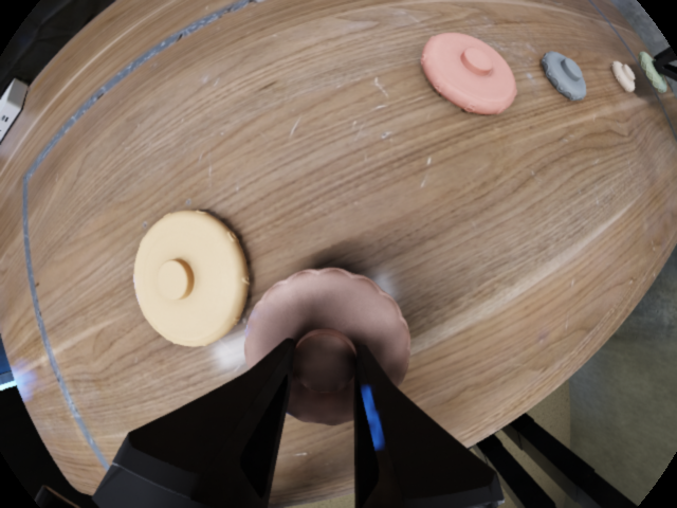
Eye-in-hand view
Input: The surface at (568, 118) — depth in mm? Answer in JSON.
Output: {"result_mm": 174}
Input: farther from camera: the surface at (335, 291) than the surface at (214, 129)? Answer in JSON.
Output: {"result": false}
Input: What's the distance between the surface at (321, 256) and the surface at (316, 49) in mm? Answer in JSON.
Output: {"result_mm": 171}
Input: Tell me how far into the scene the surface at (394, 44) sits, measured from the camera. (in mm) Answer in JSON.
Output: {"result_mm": 178}
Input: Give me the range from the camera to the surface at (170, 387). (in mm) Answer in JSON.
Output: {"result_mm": 169}
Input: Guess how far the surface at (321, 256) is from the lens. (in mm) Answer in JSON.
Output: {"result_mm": 172}
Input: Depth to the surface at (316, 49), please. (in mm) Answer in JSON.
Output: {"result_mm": 178}
